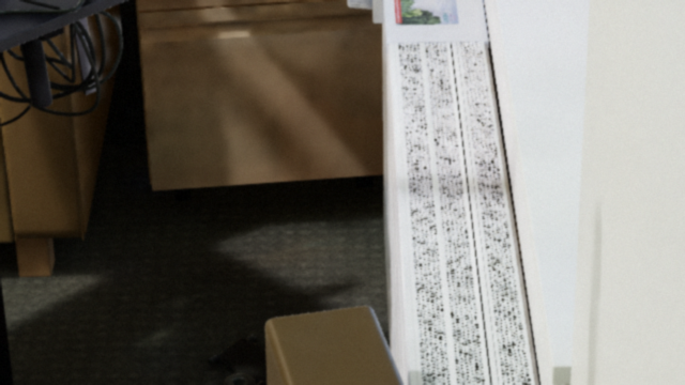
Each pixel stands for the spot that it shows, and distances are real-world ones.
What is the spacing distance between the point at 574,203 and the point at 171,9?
1377 millimetres

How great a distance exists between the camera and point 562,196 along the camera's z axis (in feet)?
6.37

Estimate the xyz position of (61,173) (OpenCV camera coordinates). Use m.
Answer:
(-0.414, -0.028, 3.188)

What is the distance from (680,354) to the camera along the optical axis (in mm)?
1150

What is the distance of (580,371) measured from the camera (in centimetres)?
164.4

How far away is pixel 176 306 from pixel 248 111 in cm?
31.7

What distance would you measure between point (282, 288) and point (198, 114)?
11.50 inches

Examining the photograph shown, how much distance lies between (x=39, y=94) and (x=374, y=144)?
85.2 centimetres

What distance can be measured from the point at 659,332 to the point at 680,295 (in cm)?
8.0

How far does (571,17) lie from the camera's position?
2255 mm

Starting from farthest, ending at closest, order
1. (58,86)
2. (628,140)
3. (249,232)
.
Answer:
(249,232), (58,86), (628,140)

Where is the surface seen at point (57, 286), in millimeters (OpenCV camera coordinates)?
(-433, 142, 3283)

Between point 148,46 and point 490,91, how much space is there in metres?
0.88

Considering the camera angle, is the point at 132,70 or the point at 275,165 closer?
the point at 275,165

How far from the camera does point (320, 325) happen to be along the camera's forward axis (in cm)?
193.4

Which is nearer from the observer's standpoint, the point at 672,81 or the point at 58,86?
the point at 672,81

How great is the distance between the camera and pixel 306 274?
329.8 centimetres

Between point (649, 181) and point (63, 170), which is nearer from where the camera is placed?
point (649, 181)

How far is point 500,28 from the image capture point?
223.7cm

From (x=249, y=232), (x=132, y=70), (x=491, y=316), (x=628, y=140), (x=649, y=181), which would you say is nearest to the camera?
(x=649, y=181)

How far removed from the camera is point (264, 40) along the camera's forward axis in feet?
10.60

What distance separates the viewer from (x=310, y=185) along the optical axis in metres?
3.53

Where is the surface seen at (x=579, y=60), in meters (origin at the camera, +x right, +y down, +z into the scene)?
(0.238, -0.133, 2.170)
